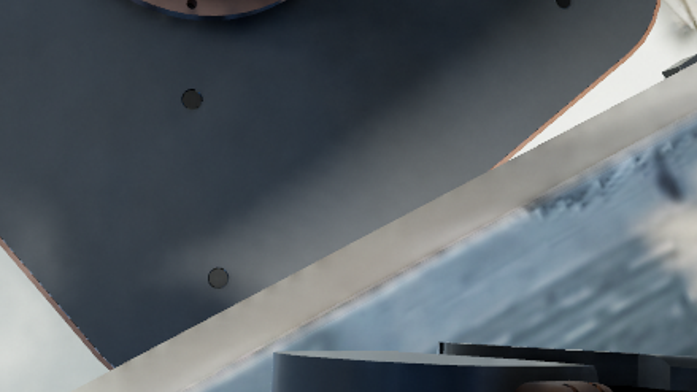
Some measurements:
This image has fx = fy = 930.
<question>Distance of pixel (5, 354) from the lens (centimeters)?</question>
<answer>Roughly 77.7 cm</answer>
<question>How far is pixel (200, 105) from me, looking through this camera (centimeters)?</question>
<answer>Roughly 55.9 cm</answer>
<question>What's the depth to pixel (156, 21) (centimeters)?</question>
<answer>Roughly 55.5 cm</answer>
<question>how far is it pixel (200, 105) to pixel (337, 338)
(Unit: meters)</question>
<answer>Roughly 0.457 m</answer>
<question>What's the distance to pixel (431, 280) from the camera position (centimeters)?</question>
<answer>Roughly 12.0 cm</answer>
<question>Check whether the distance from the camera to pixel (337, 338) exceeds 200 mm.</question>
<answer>No</answer>
